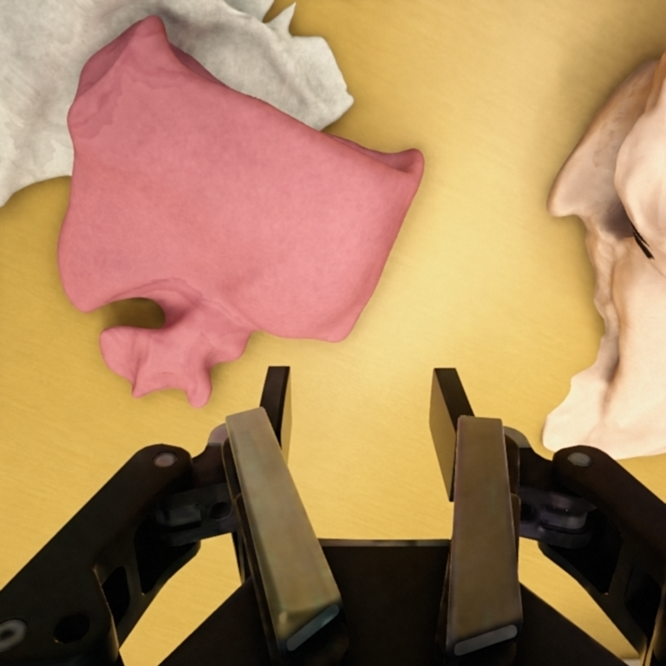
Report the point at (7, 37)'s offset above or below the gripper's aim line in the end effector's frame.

102 mm up

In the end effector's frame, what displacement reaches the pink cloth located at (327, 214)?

12 mm left, then 27 mm up, then 118 mm forward

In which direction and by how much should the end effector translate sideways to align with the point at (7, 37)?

154 mm left

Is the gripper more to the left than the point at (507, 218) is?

yes

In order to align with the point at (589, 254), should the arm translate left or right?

right

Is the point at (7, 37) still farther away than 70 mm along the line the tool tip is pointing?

yes

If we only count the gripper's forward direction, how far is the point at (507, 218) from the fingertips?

181 mm

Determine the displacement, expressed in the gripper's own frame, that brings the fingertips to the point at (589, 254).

142 mm right, then 13 mm down, then 179 mm forward

